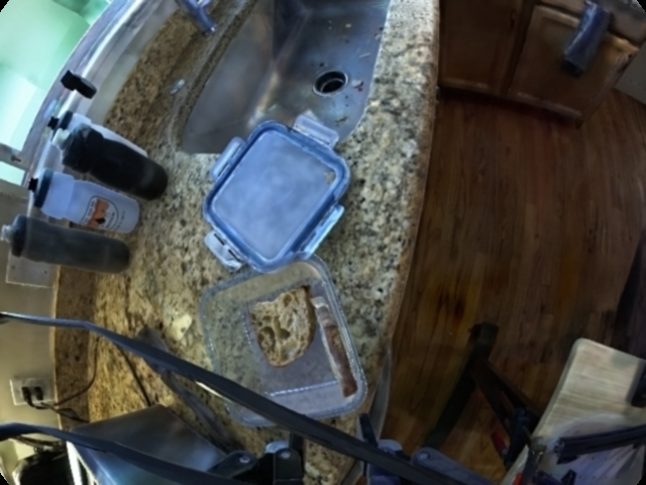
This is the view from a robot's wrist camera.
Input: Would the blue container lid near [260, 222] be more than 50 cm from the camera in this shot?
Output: No.
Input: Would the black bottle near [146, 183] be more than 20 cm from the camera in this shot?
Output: Yes.
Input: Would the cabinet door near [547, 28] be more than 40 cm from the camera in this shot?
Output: Yes.
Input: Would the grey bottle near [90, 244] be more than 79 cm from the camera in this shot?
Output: No.
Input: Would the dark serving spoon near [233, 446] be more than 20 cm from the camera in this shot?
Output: Yes.
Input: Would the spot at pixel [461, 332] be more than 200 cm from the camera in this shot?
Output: No.
